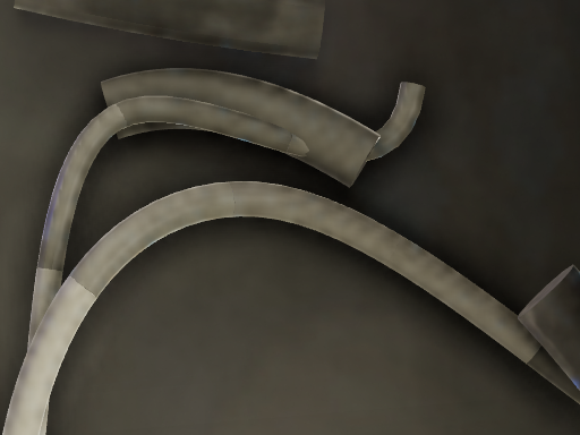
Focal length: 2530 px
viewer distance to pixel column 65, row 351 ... 55.3 cm
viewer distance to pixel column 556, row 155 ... 59.1 cm
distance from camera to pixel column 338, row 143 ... 57.3 cm
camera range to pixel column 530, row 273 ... 58.8 cm
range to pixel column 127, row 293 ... 58.1 cm
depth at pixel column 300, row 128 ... 57.4 cm
